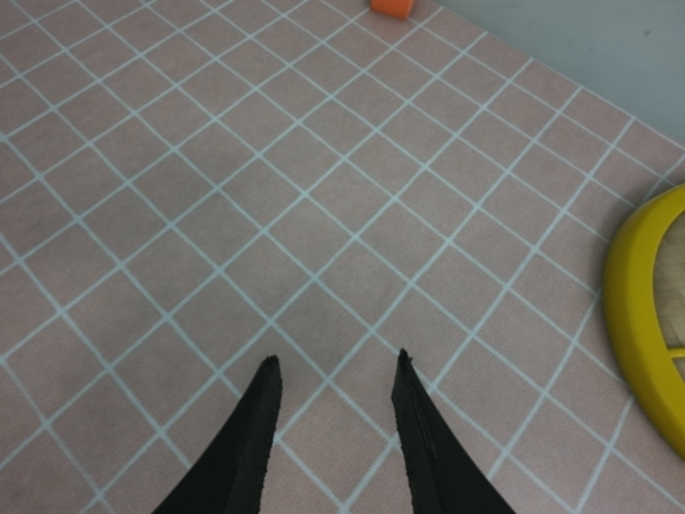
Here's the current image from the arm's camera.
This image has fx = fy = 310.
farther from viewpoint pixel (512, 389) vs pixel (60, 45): pixel (60, 45)
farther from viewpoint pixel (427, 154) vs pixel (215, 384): pixel (427, 154)
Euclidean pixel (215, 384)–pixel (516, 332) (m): 0.180
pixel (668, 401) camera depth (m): 0.165
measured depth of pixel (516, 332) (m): 0.190
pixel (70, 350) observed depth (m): 0.177
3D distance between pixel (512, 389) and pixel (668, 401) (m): 0.076
